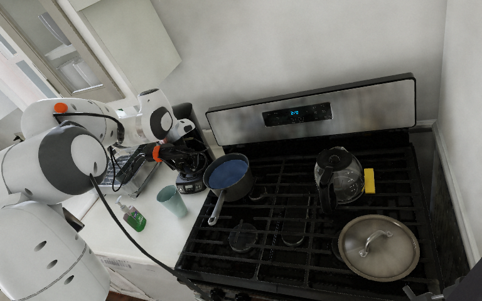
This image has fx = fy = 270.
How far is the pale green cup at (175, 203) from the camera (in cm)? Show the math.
Physical size ~ 14.3 cm
Edges: (161, 189), (186, 213)
Size in pixels = sqrt((186 - 161)**2 + (213 - 189)**2) = 35 px
Distance from the camera = focal length * physical size / size in pixels = 270 * 14.3 / 35 = 110.3 cm
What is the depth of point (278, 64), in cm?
103.3
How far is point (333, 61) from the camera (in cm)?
96.2
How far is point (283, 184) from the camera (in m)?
1.017
